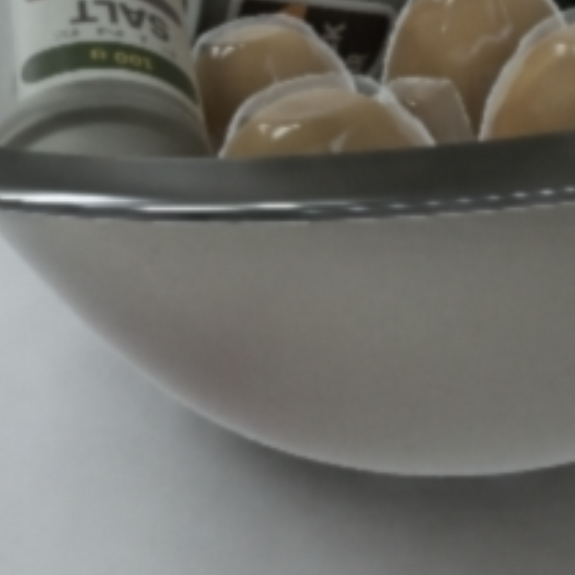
depth reading for the spot at [330, 523] (cm) = 12.6
depth margin the spot at [269, 474] over the spot at [275, 310] (cm) = 5.6
the spot at [460, 468] distance to camera (cm) = 11.0
the spot at [34, 100] rearward offset from the spot at [192, 178] (cm) = 5.5
